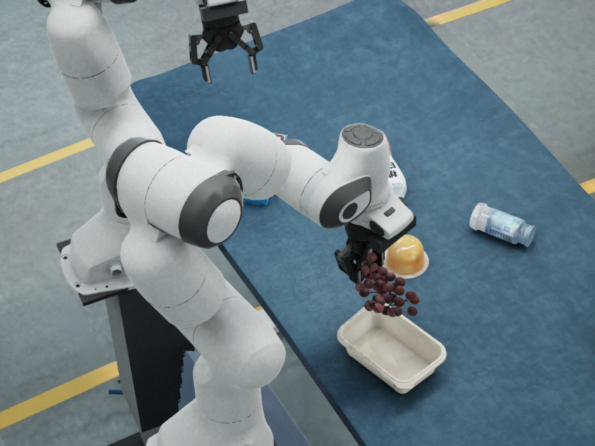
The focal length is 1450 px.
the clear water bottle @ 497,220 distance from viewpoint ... 9.3 feet
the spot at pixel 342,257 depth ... 8.2 feet
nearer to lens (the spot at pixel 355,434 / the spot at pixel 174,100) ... The spot at pixel 355,434
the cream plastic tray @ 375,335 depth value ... 8.9 feet
